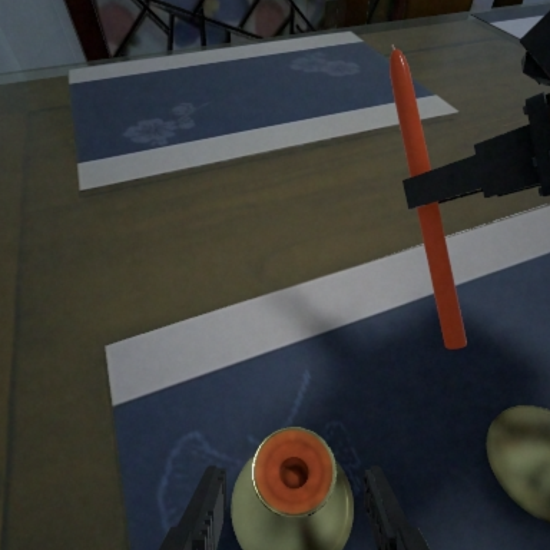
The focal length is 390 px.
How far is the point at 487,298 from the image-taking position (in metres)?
0.297

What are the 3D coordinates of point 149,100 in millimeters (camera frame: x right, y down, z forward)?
(-161, -224, 519)

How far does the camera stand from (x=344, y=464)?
0.726ft

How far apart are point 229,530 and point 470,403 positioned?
0.538 feet

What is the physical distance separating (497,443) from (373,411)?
0.241 ft

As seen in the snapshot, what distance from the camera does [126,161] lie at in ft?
1.411

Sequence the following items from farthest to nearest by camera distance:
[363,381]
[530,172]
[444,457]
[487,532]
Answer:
[363,381]
[444,457]
[487,532]
[530,172]

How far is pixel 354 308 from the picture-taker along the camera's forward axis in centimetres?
29.4

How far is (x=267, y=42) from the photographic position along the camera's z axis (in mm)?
648

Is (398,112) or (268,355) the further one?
(268,355)

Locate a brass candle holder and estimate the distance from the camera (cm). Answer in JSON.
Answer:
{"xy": [305, 503], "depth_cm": 15.0}

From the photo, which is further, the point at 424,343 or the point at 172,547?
the point at 424,343

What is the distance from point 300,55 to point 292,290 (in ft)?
1.525

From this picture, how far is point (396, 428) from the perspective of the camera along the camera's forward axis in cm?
23.4

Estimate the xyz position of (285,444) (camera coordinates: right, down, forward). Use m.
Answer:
(0.005, 0.074, 0.165)

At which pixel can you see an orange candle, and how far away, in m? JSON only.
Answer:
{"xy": [440, 259], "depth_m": 0.205}

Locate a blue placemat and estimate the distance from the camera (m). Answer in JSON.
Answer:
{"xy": [145, 121], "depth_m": 0.486}

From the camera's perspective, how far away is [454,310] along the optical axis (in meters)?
0.206

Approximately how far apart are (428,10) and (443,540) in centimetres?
112.9

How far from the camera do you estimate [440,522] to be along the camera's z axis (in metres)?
0.200
